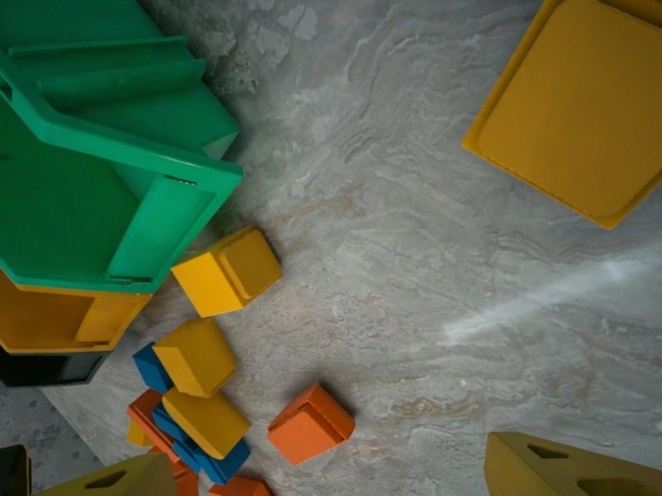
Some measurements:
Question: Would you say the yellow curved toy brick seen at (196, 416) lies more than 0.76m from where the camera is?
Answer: no

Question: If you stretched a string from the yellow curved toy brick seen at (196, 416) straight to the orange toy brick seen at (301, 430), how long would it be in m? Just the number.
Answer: 0.111

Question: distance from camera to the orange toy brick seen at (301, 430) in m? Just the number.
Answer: 0.234

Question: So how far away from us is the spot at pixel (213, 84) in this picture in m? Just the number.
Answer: 0.183

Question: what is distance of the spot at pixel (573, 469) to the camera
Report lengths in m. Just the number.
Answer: 0.069

